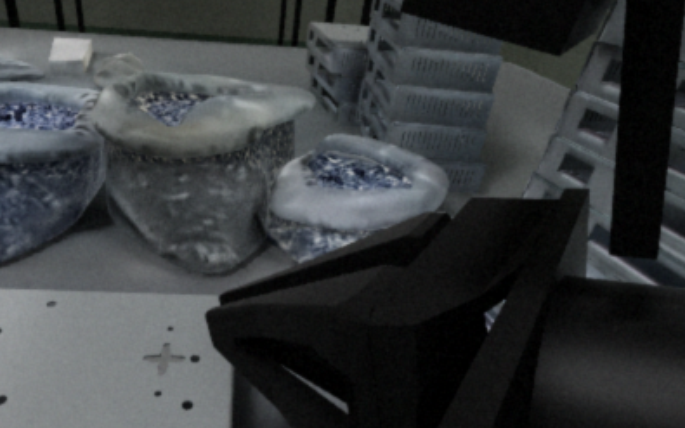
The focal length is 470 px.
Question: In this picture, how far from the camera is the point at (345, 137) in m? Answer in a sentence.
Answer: The point at (345, 137) lies at roughly 0.380 m from the camera.

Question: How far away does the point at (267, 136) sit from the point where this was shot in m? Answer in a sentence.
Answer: From where the picture was taken, the point at (267, 136) is about 0.324 m away.

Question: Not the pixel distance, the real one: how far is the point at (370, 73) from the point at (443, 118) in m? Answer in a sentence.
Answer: From the point at (370, 73) to the point at (443, 118) it is 0.120 m.

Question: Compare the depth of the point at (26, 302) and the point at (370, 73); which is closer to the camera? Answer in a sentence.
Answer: In the depth comparison of the point at (26, 302) and the point at (370, 73), the closer one is the point at (26, 302).

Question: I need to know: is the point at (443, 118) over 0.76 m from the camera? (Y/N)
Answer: N.

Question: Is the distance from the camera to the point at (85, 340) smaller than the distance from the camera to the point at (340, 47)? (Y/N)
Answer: Y.

